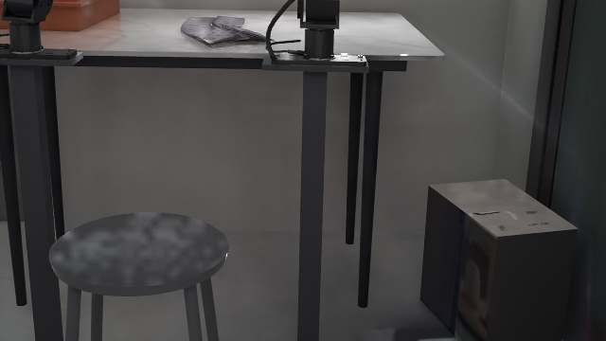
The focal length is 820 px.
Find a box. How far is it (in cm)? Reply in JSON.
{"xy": [495, 239], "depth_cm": 188.7}
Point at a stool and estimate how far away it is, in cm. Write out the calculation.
Location: (129, 251)
Edges: (57, 276), (211, 276)
Size in the image = 211 − 57 = 154 px
Real size ≈ 26.4 cm
Depth = focal length × real size ÷ size in the image = 820 × 26.4 ÷ 154 = 140.6 cm
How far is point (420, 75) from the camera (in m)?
2.61
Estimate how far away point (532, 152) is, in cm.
233.4
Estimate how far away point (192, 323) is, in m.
1.45
